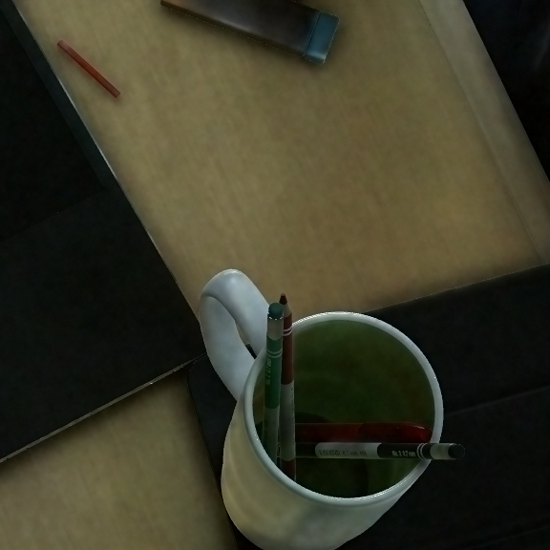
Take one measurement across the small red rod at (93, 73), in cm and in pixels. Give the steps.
Real size ≈ 4.2 cm
Opposite edges: (58, 41), (119, 96)
Size in pixels = √((119 - 58)² + (96 - 41)²) = 82 px
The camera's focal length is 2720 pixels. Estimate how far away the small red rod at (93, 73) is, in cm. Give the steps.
Depth = focal length × real size / size in pixels = 2720 × 4.2 / 82 = 139.3 cm
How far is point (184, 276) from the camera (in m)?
1.337
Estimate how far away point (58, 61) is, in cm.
136.7
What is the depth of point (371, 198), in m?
1.354
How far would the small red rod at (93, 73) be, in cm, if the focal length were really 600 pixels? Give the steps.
Depth = focal length × real size / size in pixels = 600 × 4.2 / 82 = 30.7 cm
